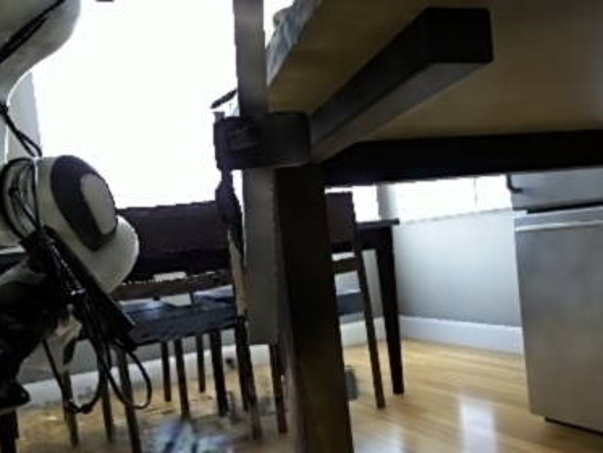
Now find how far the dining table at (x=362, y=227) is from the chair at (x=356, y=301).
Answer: roughly 1.0 ft
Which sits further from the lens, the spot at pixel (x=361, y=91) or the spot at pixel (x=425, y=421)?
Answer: the spot at pixel (x=425, y=421)
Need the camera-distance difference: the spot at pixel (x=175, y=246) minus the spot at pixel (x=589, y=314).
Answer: roughly 1.2 ft
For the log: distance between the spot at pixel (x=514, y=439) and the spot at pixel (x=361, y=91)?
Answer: roughly 5.4 ft
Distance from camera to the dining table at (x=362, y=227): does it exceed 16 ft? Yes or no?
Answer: no
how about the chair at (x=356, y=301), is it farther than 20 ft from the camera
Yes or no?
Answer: no
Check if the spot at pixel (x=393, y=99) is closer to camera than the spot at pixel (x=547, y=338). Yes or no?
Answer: yes
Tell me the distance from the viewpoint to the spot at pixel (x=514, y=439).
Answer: roughly 5.9 ft
